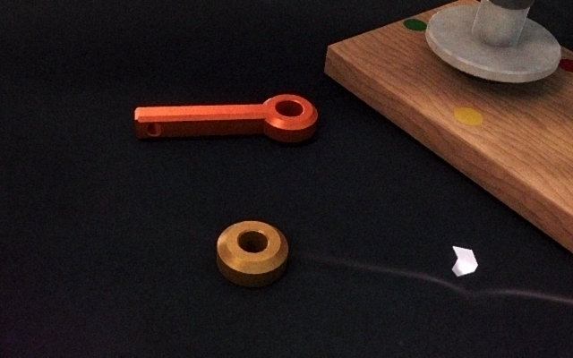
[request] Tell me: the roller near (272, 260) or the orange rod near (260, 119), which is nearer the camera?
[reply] the roller
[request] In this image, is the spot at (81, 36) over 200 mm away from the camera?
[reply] yes
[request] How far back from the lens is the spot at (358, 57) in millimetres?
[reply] 324 mm
